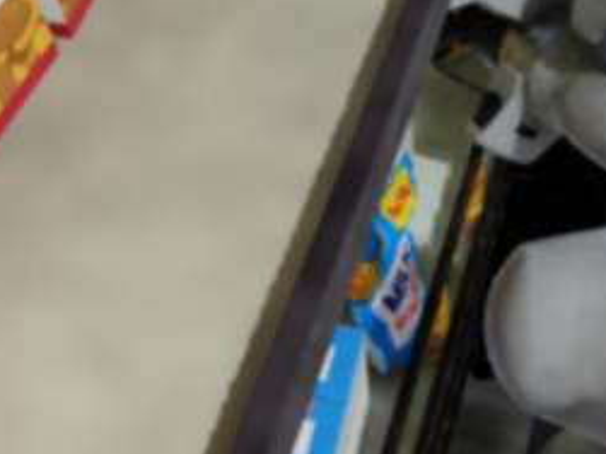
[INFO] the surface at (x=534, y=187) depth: 1647mm
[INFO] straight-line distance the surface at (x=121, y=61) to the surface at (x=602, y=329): 259mm
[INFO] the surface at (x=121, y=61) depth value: 422mm
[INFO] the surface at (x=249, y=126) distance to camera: 395mm
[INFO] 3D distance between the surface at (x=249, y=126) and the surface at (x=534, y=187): 1326mm
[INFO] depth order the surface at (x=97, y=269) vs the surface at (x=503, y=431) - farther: the surface at (x=503, y=431)
